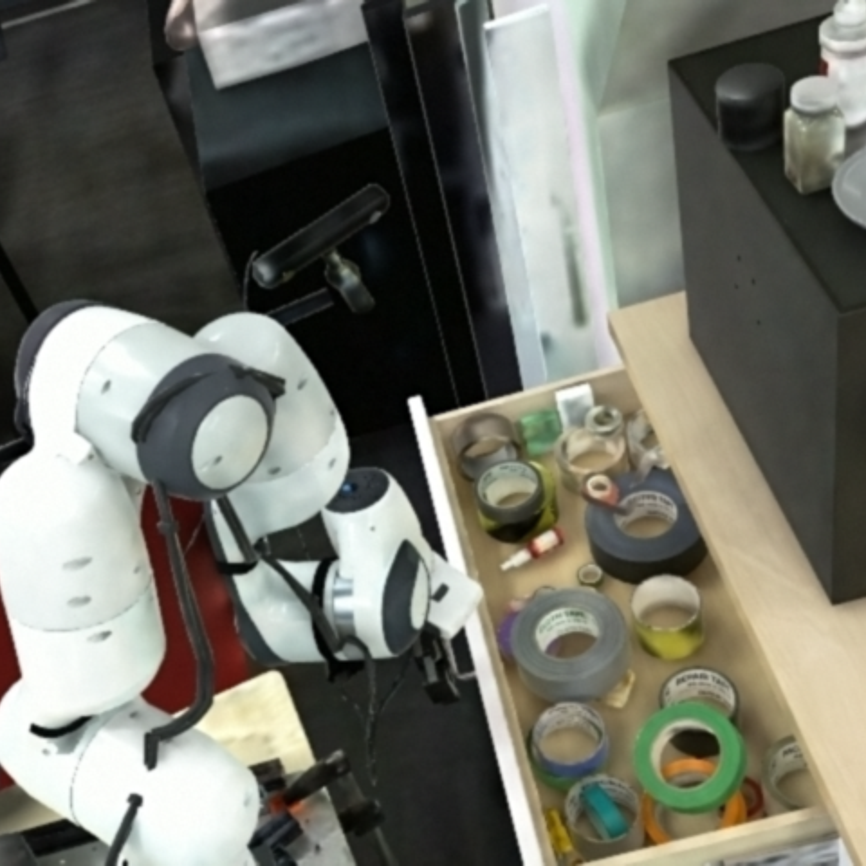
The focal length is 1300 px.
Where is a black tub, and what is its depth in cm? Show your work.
Location: (753, 114)
Opposite edges: (750, 63), (750, 151)
Span in pixels = 151 − 63 = 88 px
Real span ≈ 8.4 cm
Distance from the camera = focal length × real span ÷ span in pixels = 1300 × 8.4 ÷ 88 = 124.1 cm
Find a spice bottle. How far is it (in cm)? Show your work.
Location: (818, 125)
Opposite edges: (815, 75), (815, 190)
Span in pixels = 190 − 75 = 115 px
Real span ≈ 10.5 cm
Distance from the camera = focal length × real span ÷ span in pixels = 1300 × 10.5 ÷ 115 = 118.7 cm
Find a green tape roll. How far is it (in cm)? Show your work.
Location: (722, 776)
Opposite edges: (649, 718), (730, 799)
Span in pixels = √((730 − 649)² + (799 − 718)²) = 115 px
Real span ≈ 11.9 cm
Distance from the camera = focal length × real span ÷ span in pixels = 1300 × 11.9 ÷ 115 = 134.5 cm
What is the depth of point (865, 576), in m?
1.34
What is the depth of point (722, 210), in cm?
136.6
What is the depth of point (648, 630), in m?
1.53
